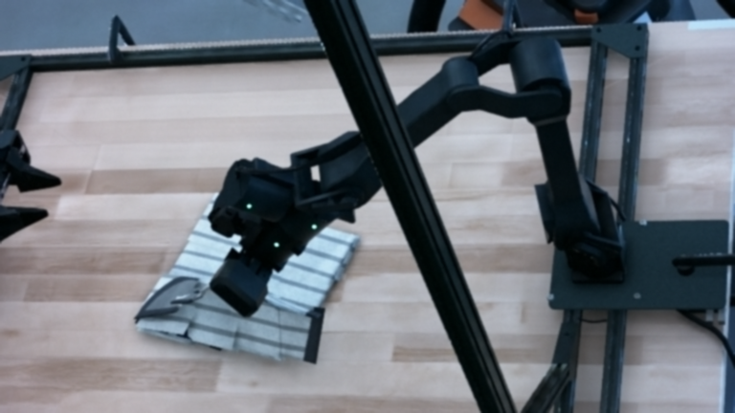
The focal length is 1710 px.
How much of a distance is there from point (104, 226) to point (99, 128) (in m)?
0.180

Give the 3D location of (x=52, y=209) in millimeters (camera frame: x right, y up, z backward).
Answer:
(-446, -5, -2420)

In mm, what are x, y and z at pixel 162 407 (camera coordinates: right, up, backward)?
(-262, -257, -2180)

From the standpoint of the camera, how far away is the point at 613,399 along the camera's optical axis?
78.72 inches

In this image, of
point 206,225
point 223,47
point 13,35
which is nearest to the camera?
point 206,225

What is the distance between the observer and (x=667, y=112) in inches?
88.24

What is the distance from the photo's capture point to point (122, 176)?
7.947ft

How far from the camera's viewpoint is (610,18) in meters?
2.670

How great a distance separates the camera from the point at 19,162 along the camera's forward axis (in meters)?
2.192

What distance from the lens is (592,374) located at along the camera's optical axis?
204.8cm

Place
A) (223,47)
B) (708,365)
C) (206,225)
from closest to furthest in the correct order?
(708,365), (206,225), (223,47)

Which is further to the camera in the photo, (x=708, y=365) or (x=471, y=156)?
(x=471, y=156)

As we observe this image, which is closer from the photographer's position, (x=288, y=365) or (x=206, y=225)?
(x=288, y=365)

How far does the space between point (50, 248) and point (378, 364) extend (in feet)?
1.760

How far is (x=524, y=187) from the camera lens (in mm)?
2231

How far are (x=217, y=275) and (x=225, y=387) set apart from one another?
0.272 m

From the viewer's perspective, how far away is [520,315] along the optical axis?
2121mm

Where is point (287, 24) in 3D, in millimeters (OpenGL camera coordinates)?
(-166, 379, -3559)

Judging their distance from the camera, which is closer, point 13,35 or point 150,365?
point 150,365

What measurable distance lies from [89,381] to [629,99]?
31.38 inches

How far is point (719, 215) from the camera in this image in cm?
213.0

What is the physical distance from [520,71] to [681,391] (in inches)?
18.19

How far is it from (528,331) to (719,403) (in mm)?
254
